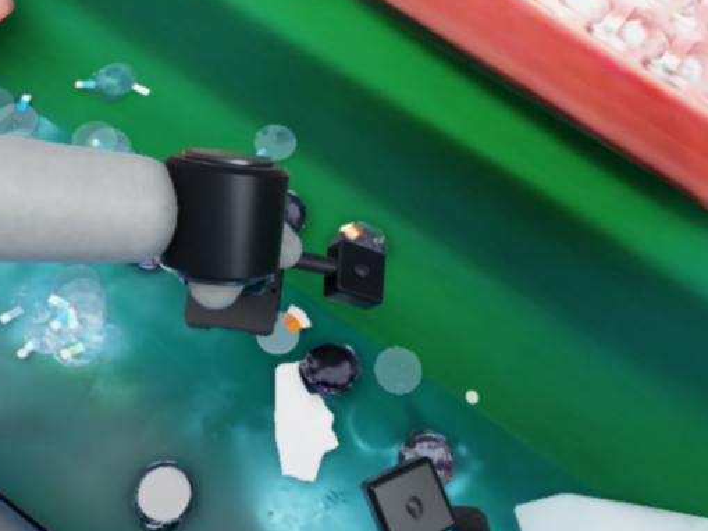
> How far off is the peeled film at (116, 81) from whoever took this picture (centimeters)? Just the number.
73.1
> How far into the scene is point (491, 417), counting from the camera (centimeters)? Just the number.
64.6
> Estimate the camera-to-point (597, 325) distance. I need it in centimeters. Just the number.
69.6
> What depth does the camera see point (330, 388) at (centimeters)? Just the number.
62.4
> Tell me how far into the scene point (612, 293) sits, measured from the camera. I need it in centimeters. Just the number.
71.2
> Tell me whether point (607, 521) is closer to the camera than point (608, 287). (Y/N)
Y.
